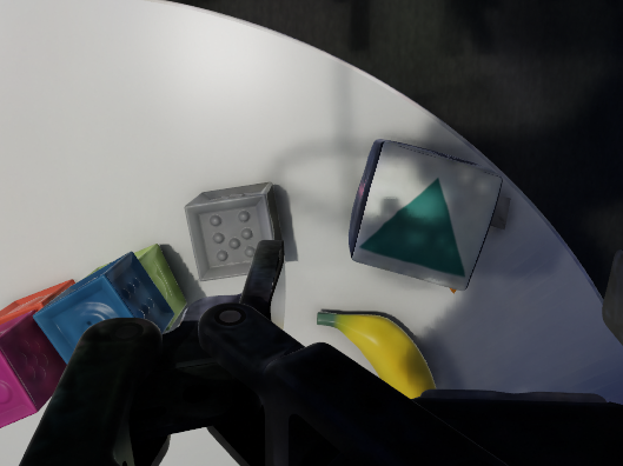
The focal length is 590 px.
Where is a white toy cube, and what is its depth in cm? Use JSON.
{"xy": [396, 233], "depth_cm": 36.7}
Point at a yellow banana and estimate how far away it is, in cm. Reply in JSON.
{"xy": [384, 345], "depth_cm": 43.5}
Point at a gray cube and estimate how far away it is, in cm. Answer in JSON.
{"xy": [216, 251], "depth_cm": 40.5}
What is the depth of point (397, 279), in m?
0.458
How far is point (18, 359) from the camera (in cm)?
38.1
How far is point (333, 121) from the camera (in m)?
0.431
